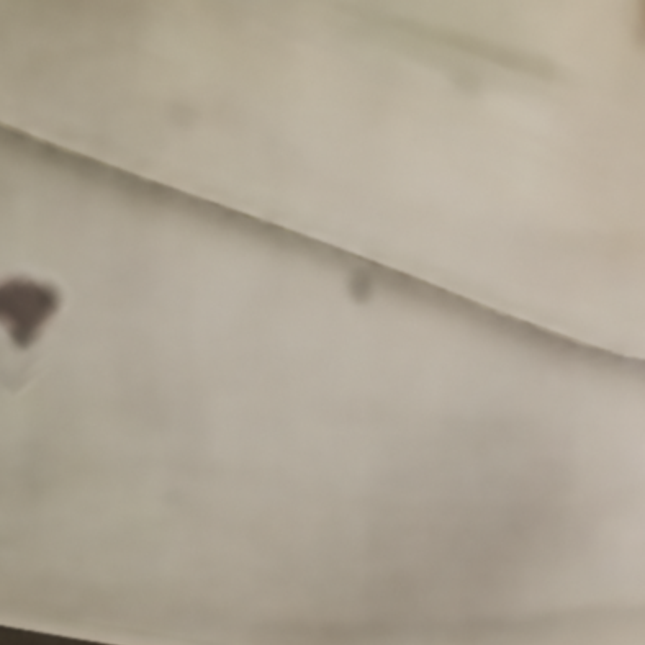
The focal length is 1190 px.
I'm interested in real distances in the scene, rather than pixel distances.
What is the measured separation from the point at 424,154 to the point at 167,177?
2.8cm

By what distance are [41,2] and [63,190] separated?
21 mm

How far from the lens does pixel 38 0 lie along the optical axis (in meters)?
0.12

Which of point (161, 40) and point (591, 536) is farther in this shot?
point (591, 536)

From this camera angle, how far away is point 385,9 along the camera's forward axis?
0.12m

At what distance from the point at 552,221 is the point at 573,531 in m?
0.04

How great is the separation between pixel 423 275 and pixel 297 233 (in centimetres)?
1.5

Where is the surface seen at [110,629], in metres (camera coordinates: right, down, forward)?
(-0.027, 0.039, 0.152)

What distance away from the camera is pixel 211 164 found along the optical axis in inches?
4.96

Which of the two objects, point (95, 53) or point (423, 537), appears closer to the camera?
point (95, 53)

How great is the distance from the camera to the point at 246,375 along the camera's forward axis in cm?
13.7

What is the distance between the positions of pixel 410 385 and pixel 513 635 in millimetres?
39

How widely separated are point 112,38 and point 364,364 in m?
0.05

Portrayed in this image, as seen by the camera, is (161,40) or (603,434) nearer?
(161,40)

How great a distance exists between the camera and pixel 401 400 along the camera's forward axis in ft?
0.46

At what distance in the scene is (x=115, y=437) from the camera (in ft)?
0.45

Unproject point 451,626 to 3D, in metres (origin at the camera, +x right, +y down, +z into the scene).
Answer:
(0.016, 0.038, 0.152)

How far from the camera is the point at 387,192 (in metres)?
0.13

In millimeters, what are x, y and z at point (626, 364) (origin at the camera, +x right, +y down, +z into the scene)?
(36, 5, 143)

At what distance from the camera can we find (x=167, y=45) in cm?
12.3

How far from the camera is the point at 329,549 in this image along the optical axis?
145mm
